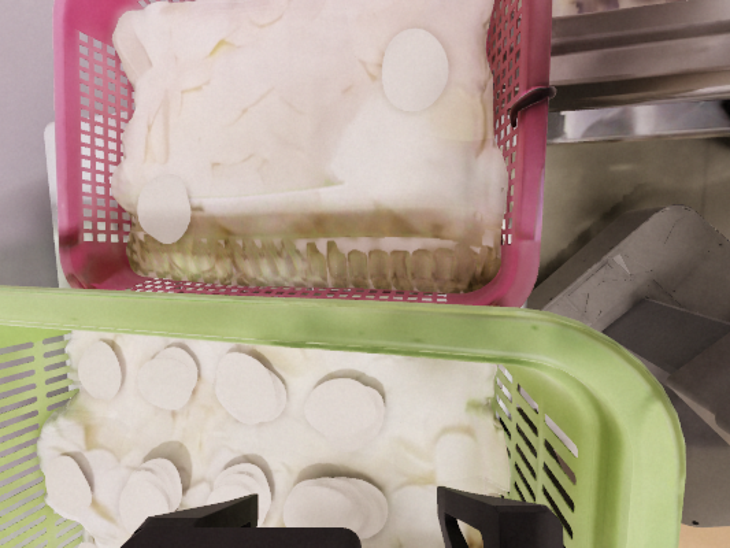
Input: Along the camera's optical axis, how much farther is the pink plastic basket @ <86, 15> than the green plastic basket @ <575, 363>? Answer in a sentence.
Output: The distance from the camera to the pink plastic basket @ <86, 15> exceeds that to the green plastic basket @ <575, 363> by 16.9 cm.
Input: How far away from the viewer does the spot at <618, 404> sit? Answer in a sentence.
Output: Relative to the camera, the spot at <618, 404> sits at a depth of 16.5 cm.
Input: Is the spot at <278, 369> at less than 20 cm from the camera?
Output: No.
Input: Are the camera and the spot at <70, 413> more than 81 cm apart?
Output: No.
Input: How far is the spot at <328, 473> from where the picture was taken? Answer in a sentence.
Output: Seen from the camera, the spot at <328, 473> lies at a depth of 35.1 cm.
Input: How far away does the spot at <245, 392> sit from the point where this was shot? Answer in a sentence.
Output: In this image, the depth of the spot at <245, 392> is roughly 35.8 cm.
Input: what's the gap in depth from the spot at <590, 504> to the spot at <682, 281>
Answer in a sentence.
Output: The camera's distance to the spot at <682, 281> is greater than its distance to the spot at <590, 504> by 69.2 cm.
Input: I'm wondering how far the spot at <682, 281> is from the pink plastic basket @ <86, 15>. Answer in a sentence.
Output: The real-world distance between the pink plastic basket @ <86, 15> and the spot at <682, 281> is approximately 111.5 cm.
